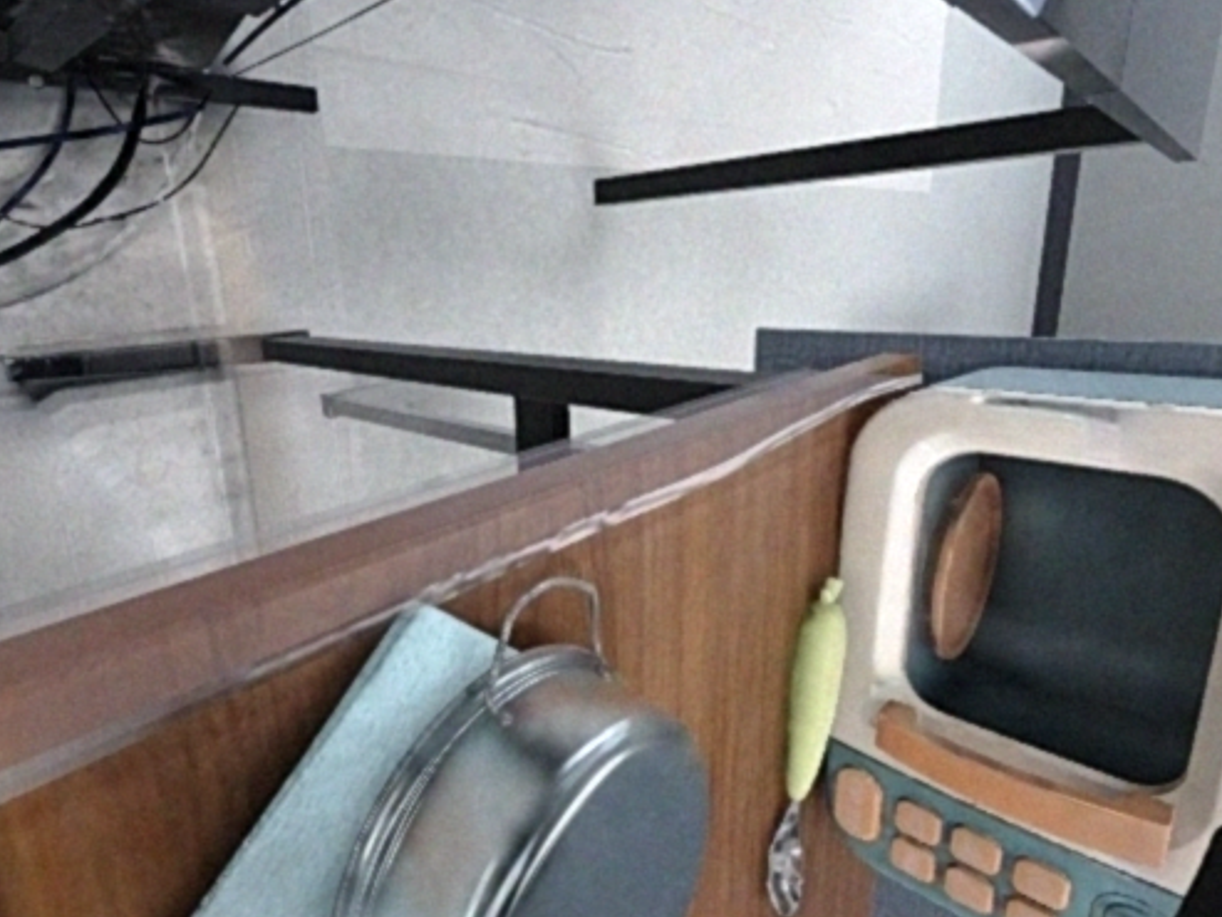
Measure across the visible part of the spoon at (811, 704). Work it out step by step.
Physical span ≈ 15.6 cm
Edges: (782, 914), (830, 578)
Span in the image = √((830 - 782)² + (914 - 578)²) = 339 px
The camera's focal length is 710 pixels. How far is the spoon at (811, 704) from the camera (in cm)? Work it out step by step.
Distance = focal length × physical span / span in the image = 710 × 15.6 / 339 = 32.7 cm
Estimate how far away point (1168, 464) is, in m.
0.232
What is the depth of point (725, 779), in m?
0.280
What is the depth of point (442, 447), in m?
1.017
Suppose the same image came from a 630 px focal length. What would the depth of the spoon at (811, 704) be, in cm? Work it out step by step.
Distance = focal length × physical span / span in the image = 630 × 15.6 / 339 = 29.0 cm
